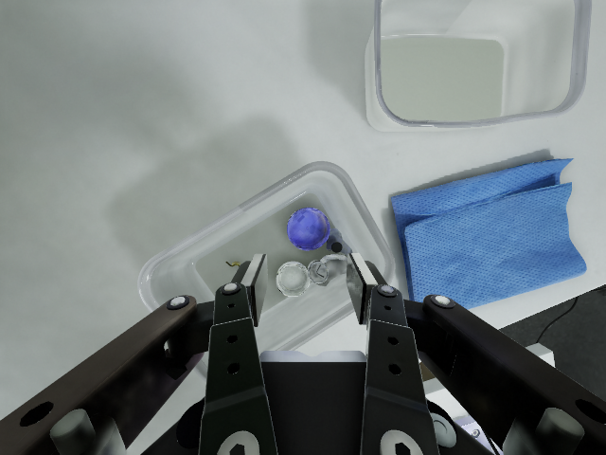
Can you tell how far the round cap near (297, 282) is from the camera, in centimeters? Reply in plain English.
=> 21.8 cm.
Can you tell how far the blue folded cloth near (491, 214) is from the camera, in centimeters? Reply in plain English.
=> 23.0 cm.
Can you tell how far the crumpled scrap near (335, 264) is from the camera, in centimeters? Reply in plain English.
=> 21.1 cm.
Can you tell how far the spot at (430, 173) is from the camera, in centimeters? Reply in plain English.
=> 22.6 cm.
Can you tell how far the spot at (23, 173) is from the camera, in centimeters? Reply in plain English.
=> 18.7 cm.
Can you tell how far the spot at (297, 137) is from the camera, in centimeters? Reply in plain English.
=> 20.8 cm.
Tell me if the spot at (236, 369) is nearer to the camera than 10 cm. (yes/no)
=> Yes
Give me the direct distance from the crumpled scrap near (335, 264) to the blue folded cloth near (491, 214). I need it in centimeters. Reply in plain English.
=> ~17.3 cm
